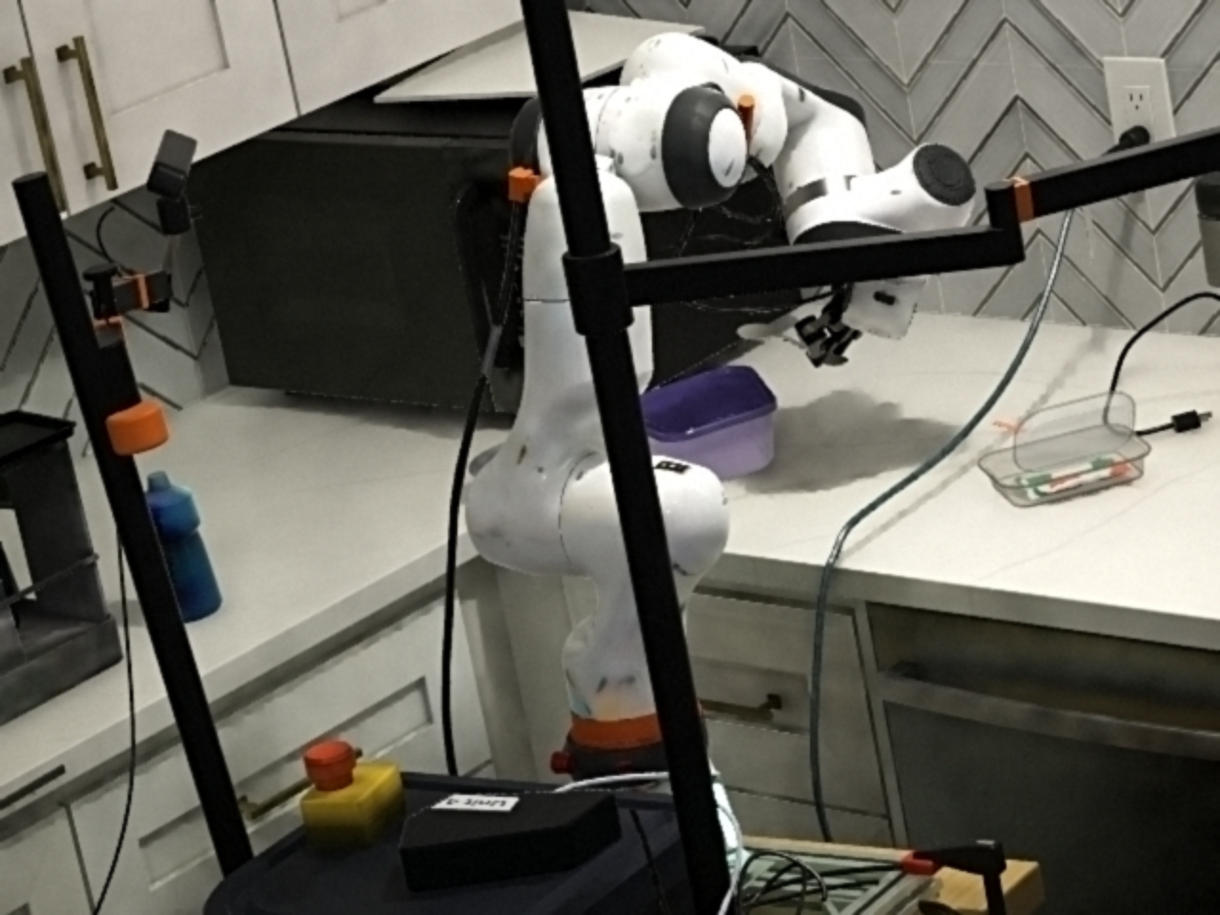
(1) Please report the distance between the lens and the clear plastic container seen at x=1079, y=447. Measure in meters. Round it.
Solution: 4.1
